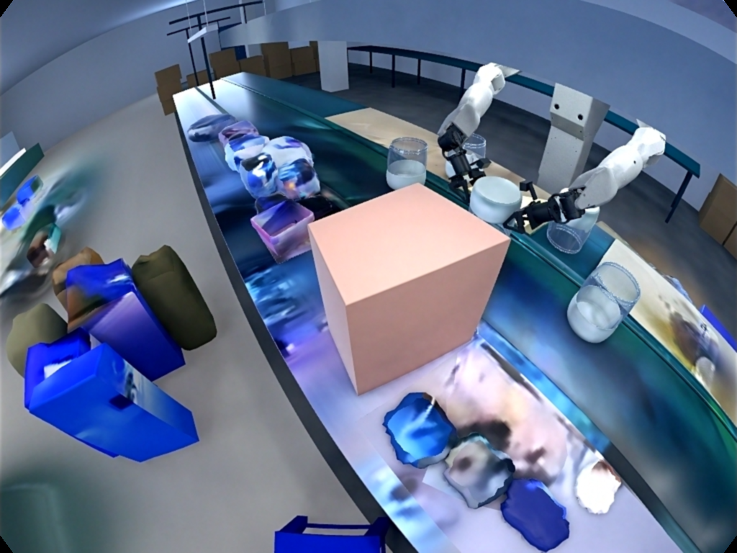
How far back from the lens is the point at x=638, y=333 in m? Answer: Approximately 0.697 m.
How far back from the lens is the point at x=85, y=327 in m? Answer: Approximately 0.937 m.
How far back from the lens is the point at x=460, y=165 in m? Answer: Approximately 0.928 m.
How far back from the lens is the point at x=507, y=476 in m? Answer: Approximately 0.490 m.
